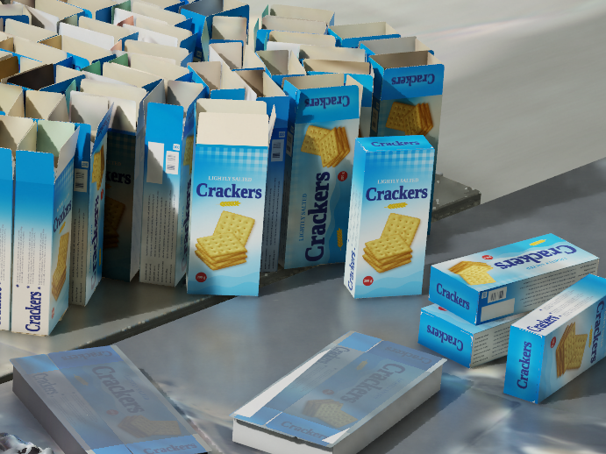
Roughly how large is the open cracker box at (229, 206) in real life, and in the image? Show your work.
Physical size ≈ 30.3 cm
Endpoints: (225, 295), (235, 99)
Size in the image = √((235 − 225)² + (295 − 99)²) = 196 px
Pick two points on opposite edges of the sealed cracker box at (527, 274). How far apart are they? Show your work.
Physical size ≈ 27.2 cm
Endpoints: (431, 301), (597, 256)
Size in the image = √((597 − 431)² + (301 − 256)²) = 172 px
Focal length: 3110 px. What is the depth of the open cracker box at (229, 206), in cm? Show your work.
Depth = focal length × physical size ÷ size in the image = 3110 × 30.3 ÷ 196 = 480.8 cm
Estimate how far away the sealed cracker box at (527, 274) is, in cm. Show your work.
Depth = focal length × physical size ÷ size in the image = 3110 × 27.2 ÷ 172 = 491.8 cm
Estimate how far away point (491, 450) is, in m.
4.41
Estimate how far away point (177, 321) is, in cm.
471.6
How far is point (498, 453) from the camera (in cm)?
439.7
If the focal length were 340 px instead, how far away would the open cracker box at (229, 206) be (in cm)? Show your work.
Depth = focal length × physical size ÷ size in the image = 340 × 30.3 ÷ 196 = 52.6 cm
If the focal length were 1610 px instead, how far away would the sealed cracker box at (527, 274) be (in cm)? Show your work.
Depth = focal length × physical size ÷ size in the image = 1610 × 27.2 ÷ 172 = 254.6 cm
